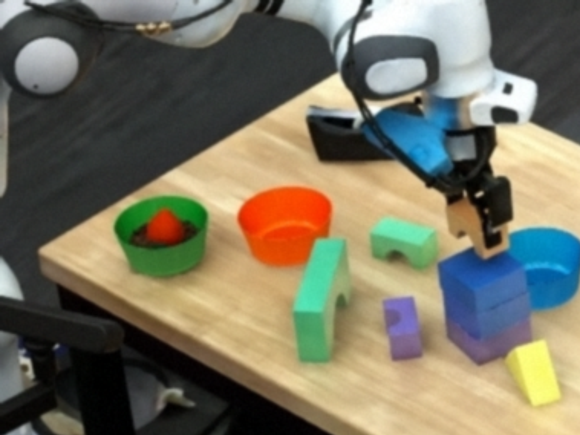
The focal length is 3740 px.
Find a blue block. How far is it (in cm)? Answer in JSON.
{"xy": [496, 279], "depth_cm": 438.5}
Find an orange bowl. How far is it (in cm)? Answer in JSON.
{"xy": [293, 218], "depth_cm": 471.2}
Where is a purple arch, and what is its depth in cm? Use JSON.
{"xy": [398, 320], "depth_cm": 448.6}
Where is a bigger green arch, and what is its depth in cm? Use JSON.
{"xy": [316, 330], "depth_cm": 444.3}
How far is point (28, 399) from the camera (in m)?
3.756
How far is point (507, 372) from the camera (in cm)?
442.4
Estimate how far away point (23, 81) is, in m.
4.033
